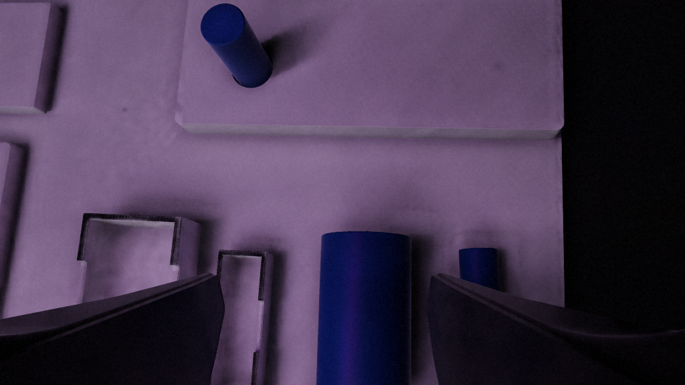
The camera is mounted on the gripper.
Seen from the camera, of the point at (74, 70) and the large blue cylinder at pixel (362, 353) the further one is the point at (74, 70).
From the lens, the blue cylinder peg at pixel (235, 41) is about 188 mm away.
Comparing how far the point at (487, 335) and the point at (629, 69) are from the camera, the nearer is the point at (487, 335).
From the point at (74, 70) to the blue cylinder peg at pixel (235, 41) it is 103 mm.
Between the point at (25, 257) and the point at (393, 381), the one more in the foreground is the point at (393, 381).
